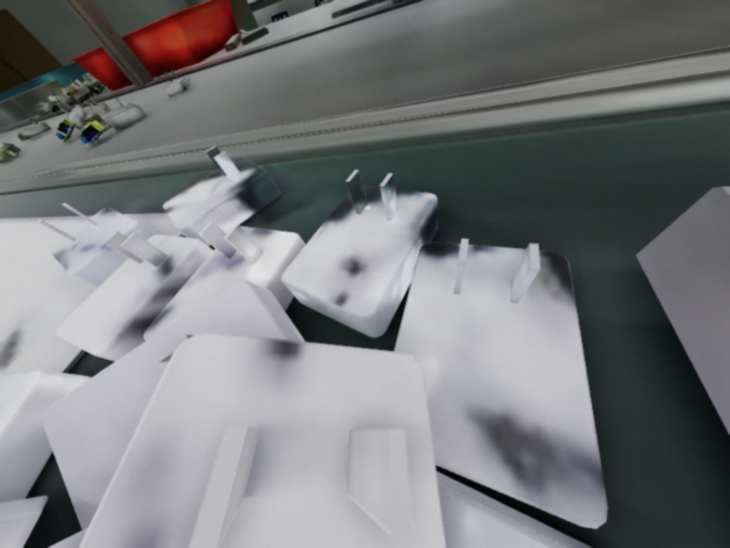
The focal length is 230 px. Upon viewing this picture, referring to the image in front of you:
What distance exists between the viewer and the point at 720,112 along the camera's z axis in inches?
3.59

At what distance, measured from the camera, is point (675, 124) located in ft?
0.307

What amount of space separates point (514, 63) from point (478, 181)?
14.8 cm

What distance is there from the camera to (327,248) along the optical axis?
0.079 metres

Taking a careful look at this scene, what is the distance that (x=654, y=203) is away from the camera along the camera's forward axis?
76mm

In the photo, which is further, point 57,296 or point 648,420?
point 57,296

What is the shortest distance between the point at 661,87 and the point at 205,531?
199 millimetres

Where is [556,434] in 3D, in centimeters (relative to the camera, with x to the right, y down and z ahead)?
(3.3, 2.8, 4.0)

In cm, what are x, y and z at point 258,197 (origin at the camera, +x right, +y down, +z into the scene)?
(-5.9, -4.2, 12.5)

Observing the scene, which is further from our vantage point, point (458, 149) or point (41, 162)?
point (41, 162)

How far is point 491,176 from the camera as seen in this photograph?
0.334 ft

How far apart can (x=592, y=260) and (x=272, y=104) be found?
1.051ft

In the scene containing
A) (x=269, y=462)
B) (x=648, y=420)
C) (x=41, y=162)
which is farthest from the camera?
(x=41, y=162)

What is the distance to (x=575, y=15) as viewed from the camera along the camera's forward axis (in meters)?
0.195

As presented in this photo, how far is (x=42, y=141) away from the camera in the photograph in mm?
531

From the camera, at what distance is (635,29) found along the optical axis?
0.155m

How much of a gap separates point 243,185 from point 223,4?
100.5 cm

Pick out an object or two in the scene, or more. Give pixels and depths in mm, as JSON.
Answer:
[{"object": "loose plug housing", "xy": [346, 278], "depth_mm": 70}]
